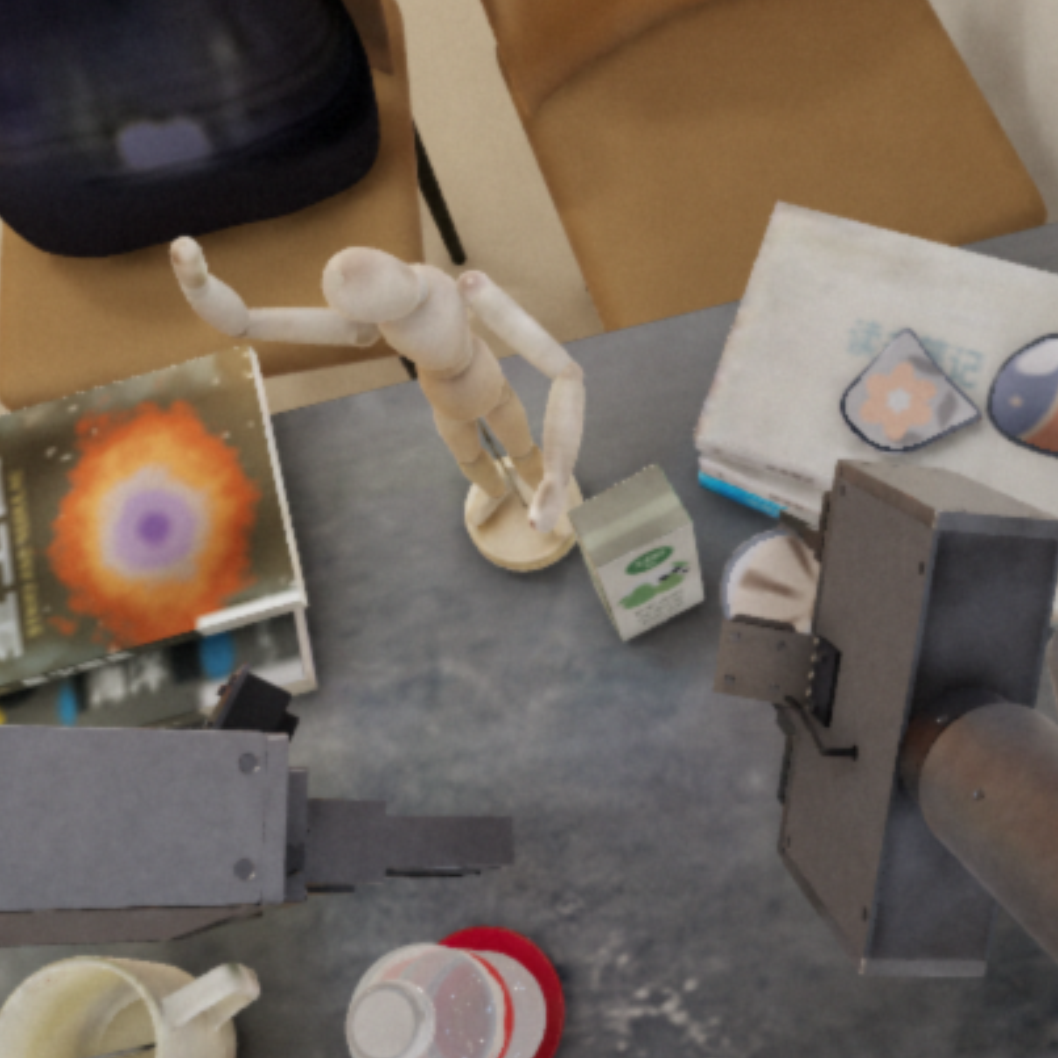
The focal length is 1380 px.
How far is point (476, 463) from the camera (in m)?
0.735
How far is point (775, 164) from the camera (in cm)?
122.0
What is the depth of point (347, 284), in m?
0.533
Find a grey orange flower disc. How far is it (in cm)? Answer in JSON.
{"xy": [920, 389], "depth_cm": 73.9}
